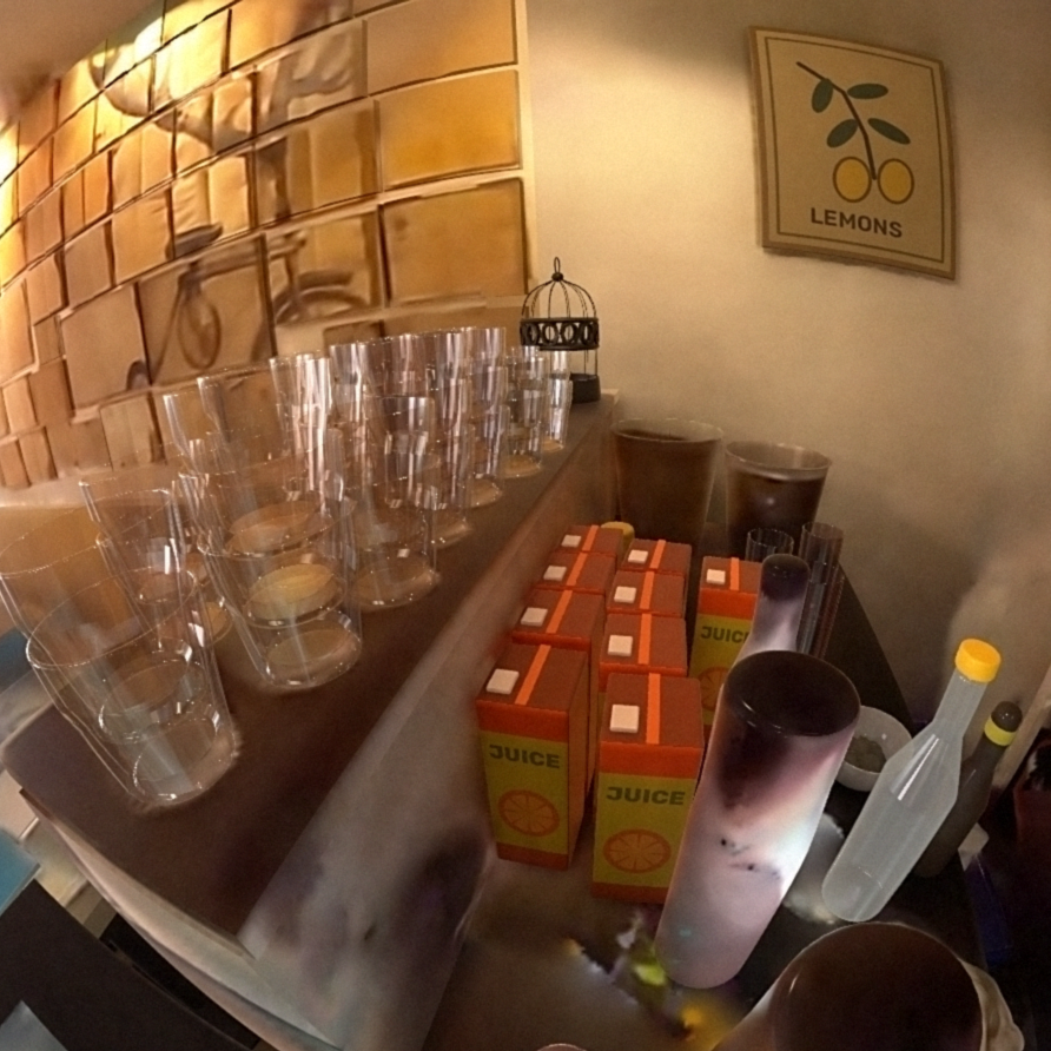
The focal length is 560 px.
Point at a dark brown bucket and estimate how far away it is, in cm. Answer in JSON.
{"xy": [655, 457], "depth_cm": 90.9}
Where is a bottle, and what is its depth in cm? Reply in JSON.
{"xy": [913, 777], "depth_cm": 31.4}
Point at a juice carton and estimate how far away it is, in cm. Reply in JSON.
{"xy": [633, 732], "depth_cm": 34.9}
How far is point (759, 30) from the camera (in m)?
0.61
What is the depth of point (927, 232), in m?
0.73
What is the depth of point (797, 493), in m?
0.82
